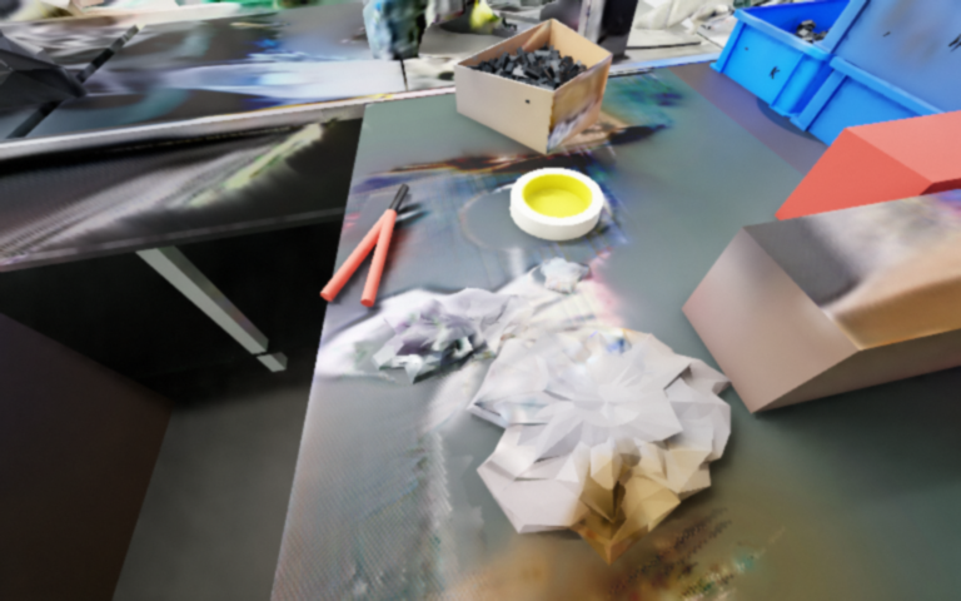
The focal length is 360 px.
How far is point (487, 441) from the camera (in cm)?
25.1
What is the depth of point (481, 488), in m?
0.233
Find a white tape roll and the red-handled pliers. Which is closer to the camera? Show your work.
White tape roll: pixel (553, 210), depth ≈ 39.4 cm
Red-handled pliers: pixel (369, 293), depth ≈ 31.9 cm
Compare the depths: 31.9 < 39.4
Closer: red-handled pliers
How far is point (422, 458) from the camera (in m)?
0.245
